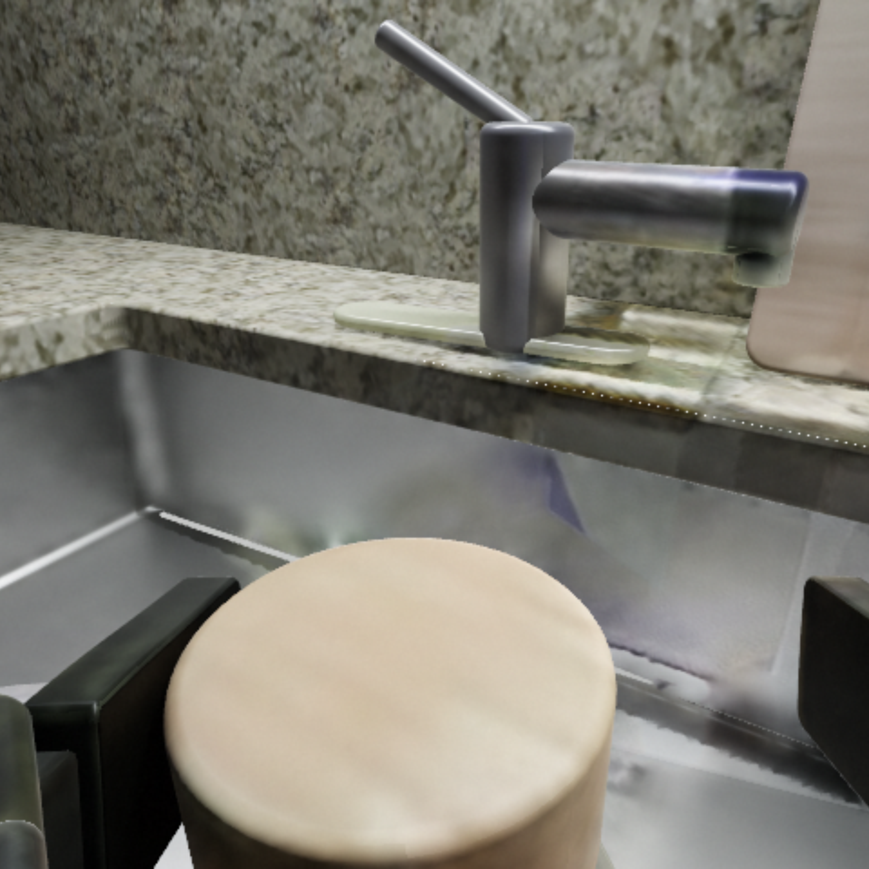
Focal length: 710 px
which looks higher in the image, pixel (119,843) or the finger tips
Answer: the finger tips
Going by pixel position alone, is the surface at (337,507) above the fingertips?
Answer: yes
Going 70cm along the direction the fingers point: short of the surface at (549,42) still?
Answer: no
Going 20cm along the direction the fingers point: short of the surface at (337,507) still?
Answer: yes
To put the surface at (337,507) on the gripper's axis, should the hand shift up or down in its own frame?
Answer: down
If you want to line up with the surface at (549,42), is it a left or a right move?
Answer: right
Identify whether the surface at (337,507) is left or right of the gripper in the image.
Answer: left
